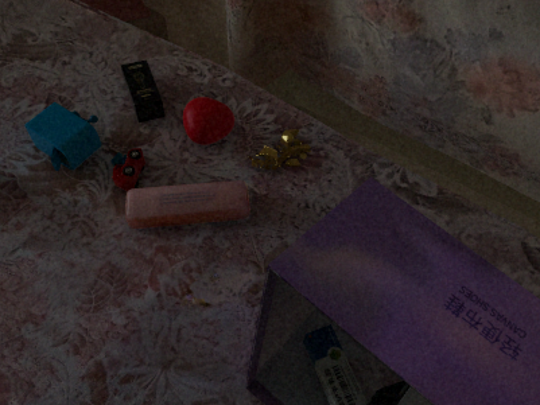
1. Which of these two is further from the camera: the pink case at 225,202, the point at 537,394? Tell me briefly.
The pink case at 225,202, by depth.
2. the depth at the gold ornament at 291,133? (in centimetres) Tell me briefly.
Close to 75.3 centimetres.
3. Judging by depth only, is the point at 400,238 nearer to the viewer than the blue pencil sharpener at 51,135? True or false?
True
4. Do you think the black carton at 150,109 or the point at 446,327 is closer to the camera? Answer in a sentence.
It looks like the point at 446,327 is nearer.
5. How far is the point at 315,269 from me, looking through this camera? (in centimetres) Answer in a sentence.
It's roughly 38.4 centimetres from the lens.
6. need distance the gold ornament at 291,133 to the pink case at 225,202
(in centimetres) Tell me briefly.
Looks like 16.1 centimetres.
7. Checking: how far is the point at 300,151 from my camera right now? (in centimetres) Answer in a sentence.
That's 74.9 centimetres.
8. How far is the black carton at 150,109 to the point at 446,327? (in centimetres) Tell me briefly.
Approximately 53.8 centimetres.
